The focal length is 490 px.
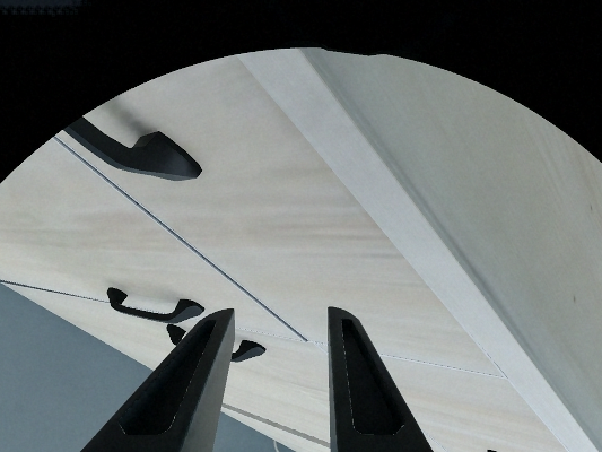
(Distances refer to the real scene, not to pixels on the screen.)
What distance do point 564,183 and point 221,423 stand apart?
123.1 centimetres

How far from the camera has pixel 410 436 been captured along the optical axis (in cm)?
7.9

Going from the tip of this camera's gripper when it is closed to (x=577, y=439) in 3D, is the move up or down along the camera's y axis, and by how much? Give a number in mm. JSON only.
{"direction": "down", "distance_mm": 85}

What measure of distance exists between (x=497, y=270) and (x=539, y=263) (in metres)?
0.04

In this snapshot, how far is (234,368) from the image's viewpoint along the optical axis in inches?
23.06

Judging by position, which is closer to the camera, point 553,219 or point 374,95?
point 374,95

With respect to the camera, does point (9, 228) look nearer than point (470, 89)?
No

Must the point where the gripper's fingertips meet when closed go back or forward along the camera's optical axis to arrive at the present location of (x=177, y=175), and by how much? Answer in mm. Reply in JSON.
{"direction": "forward", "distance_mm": 52}

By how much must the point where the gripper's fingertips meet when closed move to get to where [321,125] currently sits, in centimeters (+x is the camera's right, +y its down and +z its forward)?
(1.0, -5.4, -0.3)

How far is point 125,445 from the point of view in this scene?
0.08 meters

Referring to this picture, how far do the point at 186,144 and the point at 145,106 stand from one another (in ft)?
0.06

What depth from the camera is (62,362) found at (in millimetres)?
1023

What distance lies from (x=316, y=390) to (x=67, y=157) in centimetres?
33.5

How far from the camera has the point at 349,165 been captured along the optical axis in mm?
138

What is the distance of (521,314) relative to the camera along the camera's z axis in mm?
193

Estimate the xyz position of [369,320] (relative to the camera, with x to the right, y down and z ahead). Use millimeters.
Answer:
(35, 47, 248)

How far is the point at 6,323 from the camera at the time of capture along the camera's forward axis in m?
0.95

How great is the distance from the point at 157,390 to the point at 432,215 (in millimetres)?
91

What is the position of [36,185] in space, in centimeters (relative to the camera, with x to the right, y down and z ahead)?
(-15.7, -2.4, 29.7)

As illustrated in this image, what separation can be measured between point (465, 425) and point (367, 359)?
284 millimetres

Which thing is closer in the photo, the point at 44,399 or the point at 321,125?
the point at 321,125

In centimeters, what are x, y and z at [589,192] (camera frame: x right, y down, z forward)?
(15.5, -1.8, 26.1)

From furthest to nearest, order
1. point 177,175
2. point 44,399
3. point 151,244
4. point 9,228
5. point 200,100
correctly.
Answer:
point 44,399 → point 9,228 → point 151,244 → point 177,175 → point 200,100

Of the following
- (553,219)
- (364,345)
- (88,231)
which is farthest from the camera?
(88,231)

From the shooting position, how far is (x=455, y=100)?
16.0cm

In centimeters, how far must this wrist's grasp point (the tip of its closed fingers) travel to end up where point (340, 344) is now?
2.4

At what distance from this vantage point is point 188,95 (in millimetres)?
151
